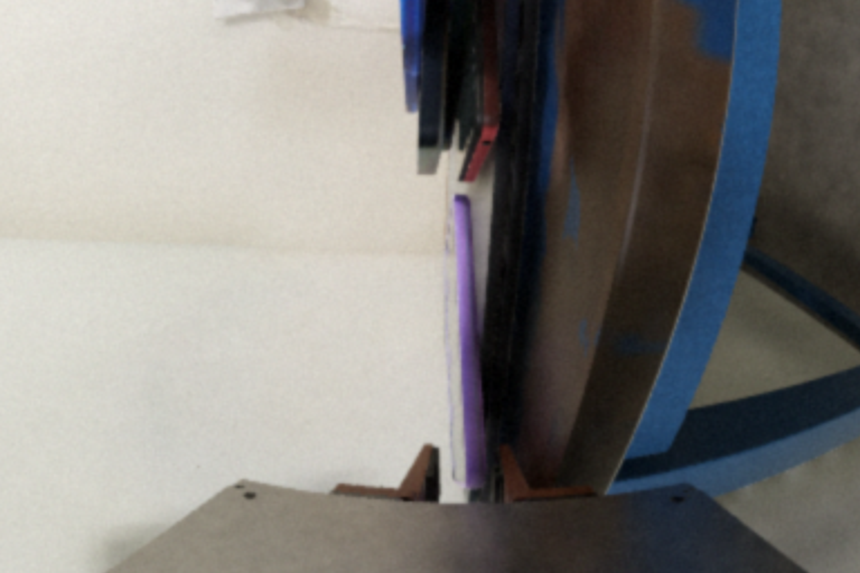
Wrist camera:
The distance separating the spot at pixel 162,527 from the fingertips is 31.0 cm.
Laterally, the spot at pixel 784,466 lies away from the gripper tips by 26.9 cm right.
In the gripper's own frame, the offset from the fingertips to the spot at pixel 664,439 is 12.6 cm right, 1.3 cm down and 5.6 cm forward.
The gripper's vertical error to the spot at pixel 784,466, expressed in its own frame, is 7.4 cm down.
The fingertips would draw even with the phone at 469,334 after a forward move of 1.0 cm.
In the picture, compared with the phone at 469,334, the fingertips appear lower.
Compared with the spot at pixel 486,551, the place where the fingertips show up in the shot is higher.
